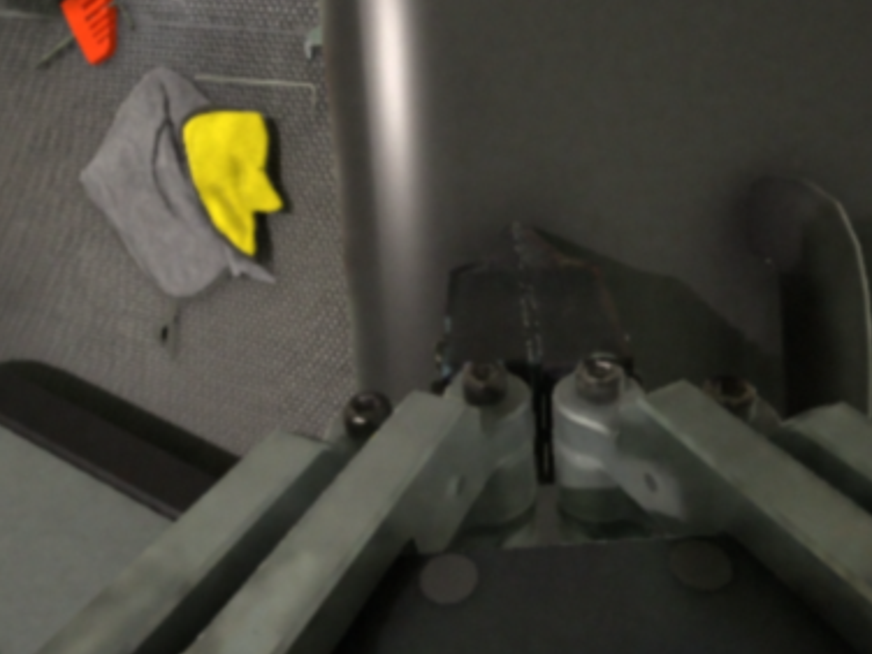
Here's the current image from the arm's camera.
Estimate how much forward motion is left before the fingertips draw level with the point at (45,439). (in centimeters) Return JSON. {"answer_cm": 20.5}
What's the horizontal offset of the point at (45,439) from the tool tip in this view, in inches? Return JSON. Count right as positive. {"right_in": -11.8}
